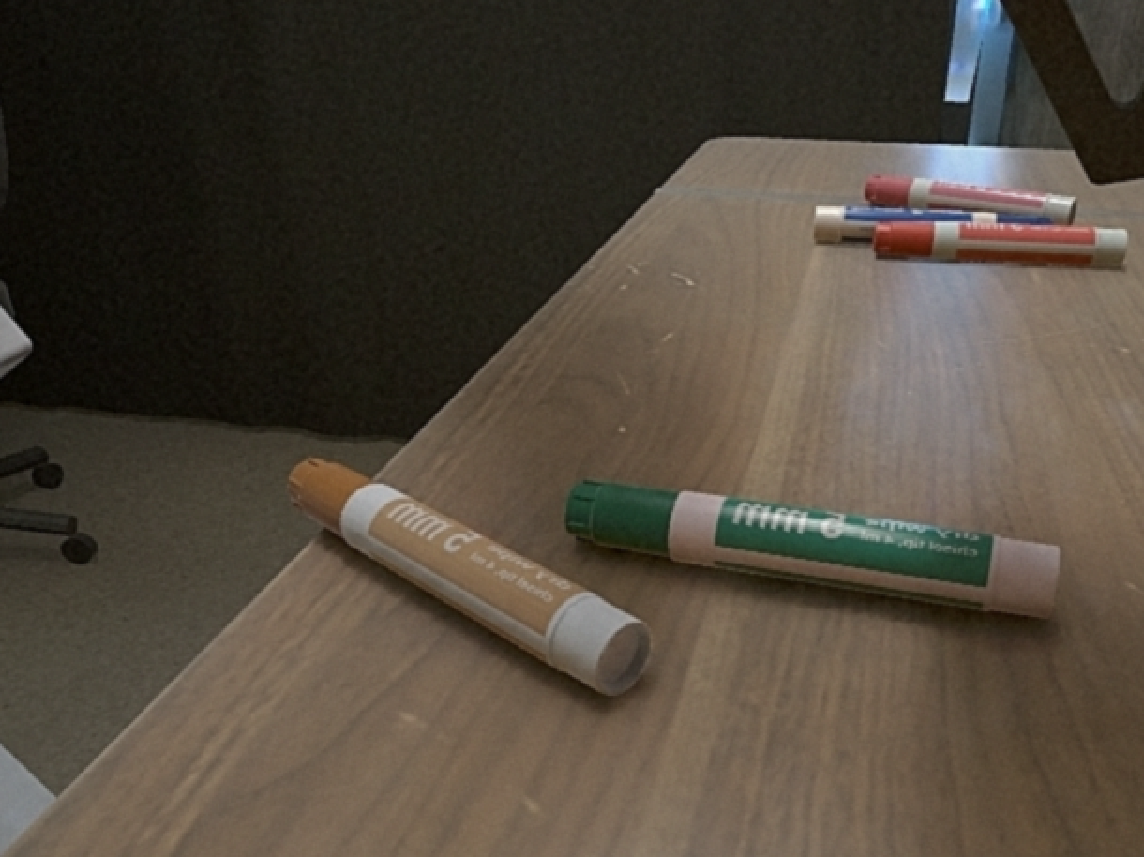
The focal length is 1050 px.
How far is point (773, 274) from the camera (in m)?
0.499
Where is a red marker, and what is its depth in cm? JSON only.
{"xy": [994, 239], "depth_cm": 51.1}
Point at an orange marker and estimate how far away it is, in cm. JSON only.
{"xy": [623, 646], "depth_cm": 22.1}
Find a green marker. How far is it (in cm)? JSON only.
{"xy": [737, 539], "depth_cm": 25.4}
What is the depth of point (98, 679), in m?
1.627
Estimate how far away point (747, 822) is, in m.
0.190
